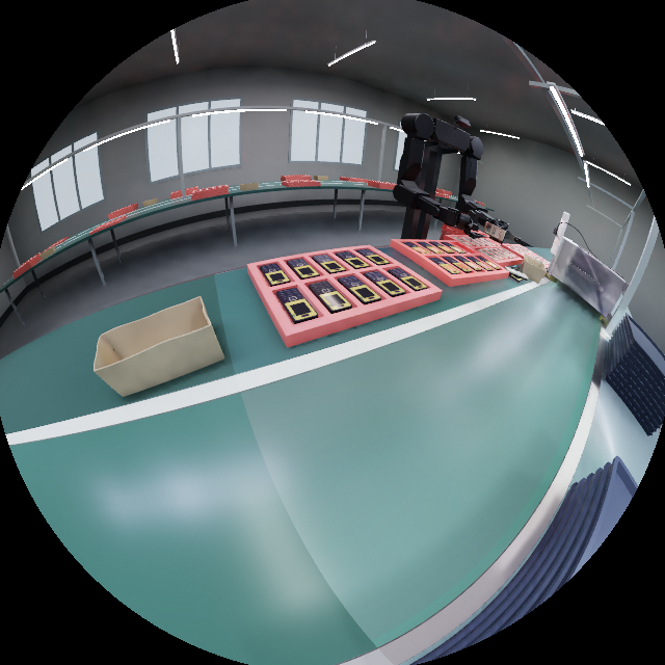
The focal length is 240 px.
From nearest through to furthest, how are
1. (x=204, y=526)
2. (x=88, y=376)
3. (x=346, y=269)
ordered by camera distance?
(x=204, y=526)
(x=88, y=376)
(x=346, y=269)

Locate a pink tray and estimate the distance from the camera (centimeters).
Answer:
(300,336), 39.9 centimeters

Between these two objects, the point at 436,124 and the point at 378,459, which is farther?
the point at 436,124

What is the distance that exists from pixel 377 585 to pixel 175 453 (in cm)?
29.3

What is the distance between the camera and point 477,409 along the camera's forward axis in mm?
320

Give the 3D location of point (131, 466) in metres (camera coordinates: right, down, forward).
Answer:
(-0.278, 0.184, 0.204)

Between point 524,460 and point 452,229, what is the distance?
62.27 inches

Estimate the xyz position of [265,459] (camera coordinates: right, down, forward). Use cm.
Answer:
(-8.3, 15.7, 25.4)

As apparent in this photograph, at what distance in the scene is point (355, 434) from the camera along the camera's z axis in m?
0.29

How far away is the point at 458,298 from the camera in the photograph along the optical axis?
0.58 meters

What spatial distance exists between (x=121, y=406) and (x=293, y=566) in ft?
1.14

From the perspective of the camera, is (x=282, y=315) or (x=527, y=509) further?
(x=282, y=315)

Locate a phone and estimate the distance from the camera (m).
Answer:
(335, 299), 0.472 m

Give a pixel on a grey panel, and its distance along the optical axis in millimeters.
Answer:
[585, 267], 650 millimeters

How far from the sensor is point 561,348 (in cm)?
45.3

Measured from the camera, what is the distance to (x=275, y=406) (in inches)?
12.41

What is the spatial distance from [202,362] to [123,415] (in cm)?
17.1

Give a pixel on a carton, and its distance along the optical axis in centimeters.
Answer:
(188, 330), 40.3 centimeters

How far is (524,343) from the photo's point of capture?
0.46 metres

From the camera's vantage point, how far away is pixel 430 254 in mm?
742

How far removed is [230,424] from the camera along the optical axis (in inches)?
11.23
